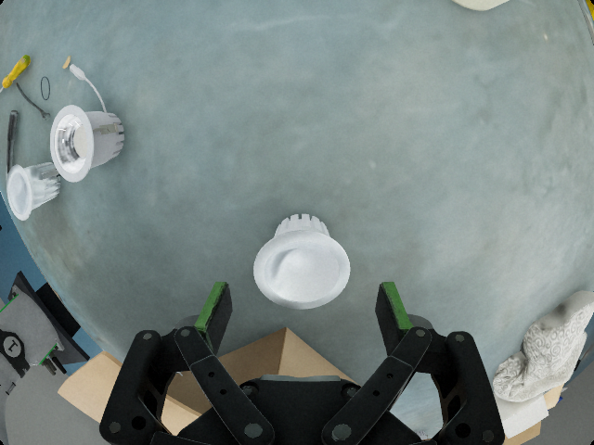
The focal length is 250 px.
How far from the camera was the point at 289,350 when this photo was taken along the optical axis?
243mm

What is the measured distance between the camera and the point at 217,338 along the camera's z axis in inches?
4.66

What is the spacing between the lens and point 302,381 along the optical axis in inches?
3.20

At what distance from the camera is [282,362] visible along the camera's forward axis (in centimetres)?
22.4

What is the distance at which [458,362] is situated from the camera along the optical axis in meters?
0.077

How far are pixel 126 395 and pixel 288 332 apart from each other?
21.4cm

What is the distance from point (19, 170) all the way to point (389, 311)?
35.8 centimetres

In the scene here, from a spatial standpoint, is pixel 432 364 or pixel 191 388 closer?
pixel 432 364

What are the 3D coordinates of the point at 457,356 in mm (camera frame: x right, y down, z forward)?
(65, 55, 79)

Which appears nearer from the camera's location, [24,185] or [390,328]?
[390,328]

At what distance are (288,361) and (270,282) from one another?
111mm

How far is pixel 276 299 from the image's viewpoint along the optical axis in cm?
18.2

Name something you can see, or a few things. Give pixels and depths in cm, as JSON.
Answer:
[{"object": "patterned cloth", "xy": [528, 372], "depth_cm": 25.3}, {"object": "small white light fixture", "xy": [284, 264], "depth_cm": 18.7}, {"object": "white led fixture", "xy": [88, 139], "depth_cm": 14.1}]

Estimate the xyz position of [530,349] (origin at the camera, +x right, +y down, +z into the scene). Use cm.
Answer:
(39.2, 21.3, 25.8)

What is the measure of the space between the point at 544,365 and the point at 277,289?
1.509 ft

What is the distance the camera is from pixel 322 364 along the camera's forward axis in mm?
276

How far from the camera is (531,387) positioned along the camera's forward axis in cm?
28.6

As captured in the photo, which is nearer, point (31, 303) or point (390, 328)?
point (390, 328)
